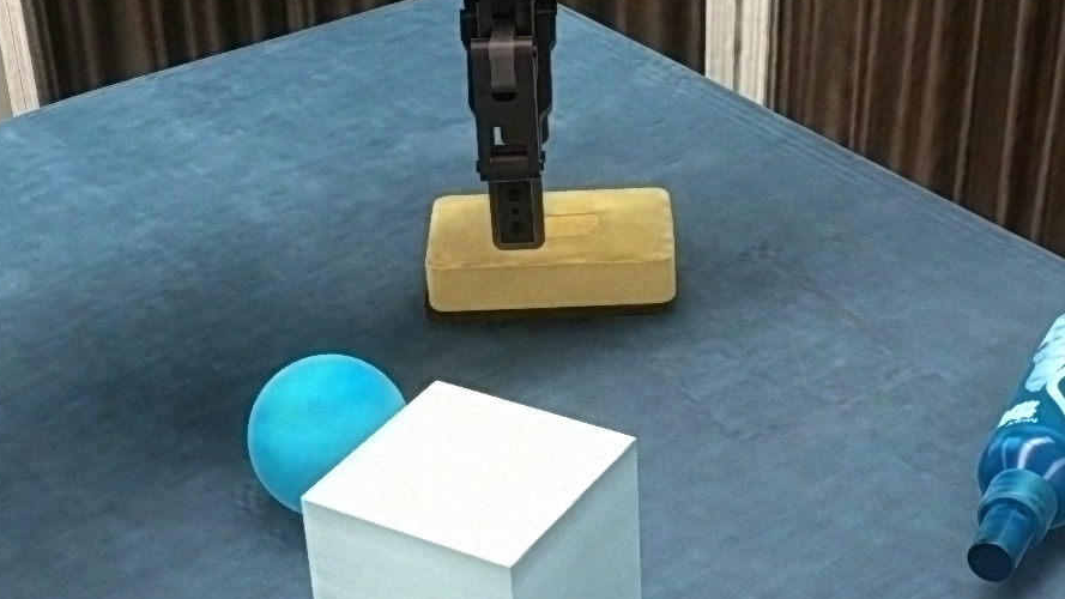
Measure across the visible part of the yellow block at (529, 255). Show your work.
Real span ≈ 10.9 cm
Edges: (425, 260), (674, 250)
Span in the image = √((674 - 425)² + (260 - 250)²) = 249 px
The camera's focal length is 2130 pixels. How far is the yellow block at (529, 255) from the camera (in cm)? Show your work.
Depth = focal length · real span / span in the image = 2130 · 10.9 / 249 = 93.2 cm
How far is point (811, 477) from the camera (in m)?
0.830
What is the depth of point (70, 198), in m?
1.068
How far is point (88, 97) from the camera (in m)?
1.173
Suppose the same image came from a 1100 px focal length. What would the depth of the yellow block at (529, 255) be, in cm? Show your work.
Depth = focal length · real span / span in the image = 1100 · 10.9 / 249 = 48.2 cm
